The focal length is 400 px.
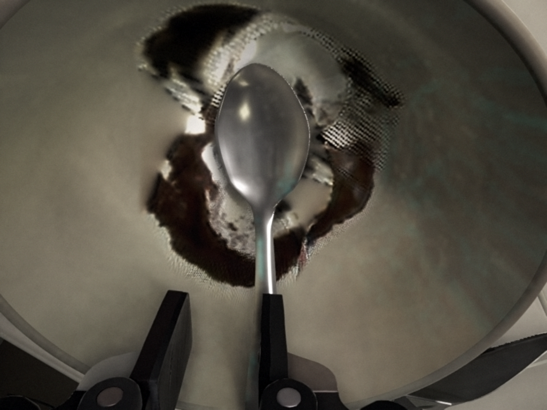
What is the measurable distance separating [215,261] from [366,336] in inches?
2.65

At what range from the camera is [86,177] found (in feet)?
0.437

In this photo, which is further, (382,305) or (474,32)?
(382,305)

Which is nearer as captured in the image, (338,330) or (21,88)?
(21,88)

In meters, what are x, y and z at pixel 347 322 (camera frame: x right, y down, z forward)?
(0.028, 0.044, 0.151)

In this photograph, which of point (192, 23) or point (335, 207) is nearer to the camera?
point (192, 23)

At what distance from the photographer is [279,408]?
0.082 meters

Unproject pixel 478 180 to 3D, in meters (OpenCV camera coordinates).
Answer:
(0.057, -0.007, 0.112)

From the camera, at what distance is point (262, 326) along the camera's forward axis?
0.362 feet

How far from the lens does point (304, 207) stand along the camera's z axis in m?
0.159

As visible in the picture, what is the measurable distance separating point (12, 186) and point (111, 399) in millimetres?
60

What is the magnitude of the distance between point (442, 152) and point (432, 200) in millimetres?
18

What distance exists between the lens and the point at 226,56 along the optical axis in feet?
0.409

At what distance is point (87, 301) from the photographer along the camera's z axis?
0.430ft

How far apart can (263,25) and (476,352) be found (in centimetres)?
11.4

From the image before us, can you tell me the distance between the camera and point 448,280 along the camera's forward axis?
0.416ft

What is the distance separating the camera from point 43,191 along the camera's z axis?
0.115m
